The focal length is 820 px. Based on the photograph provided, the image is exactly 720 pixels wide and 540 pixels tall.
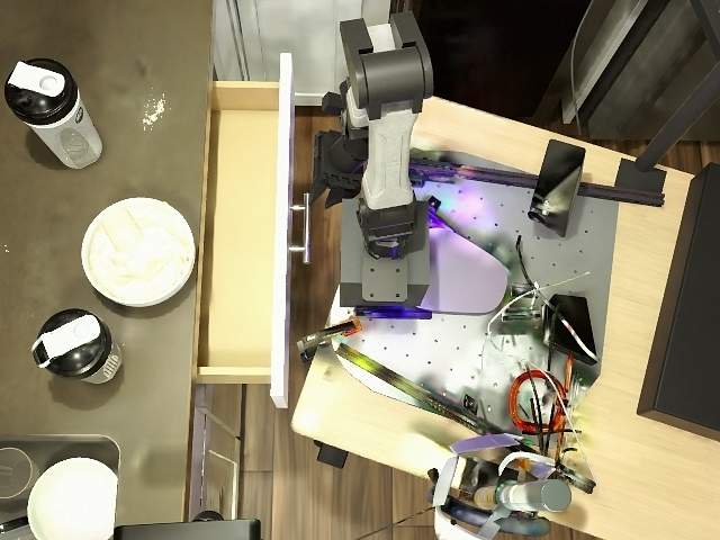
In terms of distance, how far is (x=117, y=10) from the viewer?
1405mm

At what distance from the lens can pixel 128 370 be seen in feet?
4.053

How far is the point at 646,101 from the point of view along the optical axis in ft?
6.654

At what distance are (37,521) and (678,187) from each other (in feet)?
4.112

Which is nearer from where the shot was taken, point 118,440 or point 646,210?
point 118,440

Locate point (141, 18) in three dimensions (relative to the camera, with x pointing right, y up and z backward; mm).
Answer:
(-372, 428, -1402)

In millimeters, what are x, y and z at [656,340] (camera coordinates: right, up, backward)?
(516, -122, -1434)

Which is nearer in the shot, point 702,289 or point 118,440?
point 118,440

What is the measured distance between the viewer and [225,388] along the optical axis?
1.708m

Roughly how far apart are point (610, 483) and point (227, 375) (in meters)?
0.665

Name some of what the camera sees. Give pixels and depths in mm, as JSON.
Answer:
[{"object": "black shaker lid", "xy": [27, 90], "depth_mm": 1119}, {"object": "orange cord", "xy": [515, 416], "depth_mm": 1392}]

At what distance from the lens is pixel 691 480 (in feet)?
4.569

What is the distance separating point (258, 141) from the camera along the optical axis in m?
1.533

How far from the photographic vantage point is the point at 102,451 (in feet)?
4.516

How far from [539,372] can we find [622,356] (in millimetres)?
161

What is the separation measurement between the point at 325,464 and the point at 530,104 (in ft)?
3.646

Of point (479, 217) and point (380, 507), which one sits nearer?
point (479, 217)

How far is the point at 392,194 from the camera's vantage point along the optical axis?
1139 millimetres
